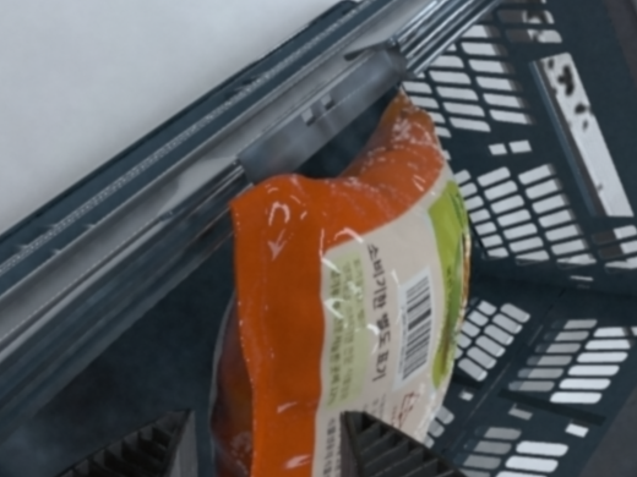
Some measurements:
which is nearer, the spot at pixel (598, 280) or the spot at pixel (310, 358)
The spot at pixel (310, 358).
how far behind the spot at pixel (335, 66), depth-wise, is the spot at pixel (181, 327)? Spell it out.
One hundred eighteen millimetres.
Pick the nearer of the spot at pixel (314, 470) and the spot at pixel (606, 5).
The spot at pixel (314, 470).
Checking: how far is the spot at pixel (606, 283) from my camera right now? Spell it out.
Three hundred twenty-six millimetres.
Give me the direct distance from the spot at pixel (310, 358) to the spot at pixel (335, 66). Spell it out.
Eighty-two millimetres.
The spot at pixel (181, 327) and the spot at pixel (598, 280): distance? Spell it out.
Two hundred fourteen millimetres.
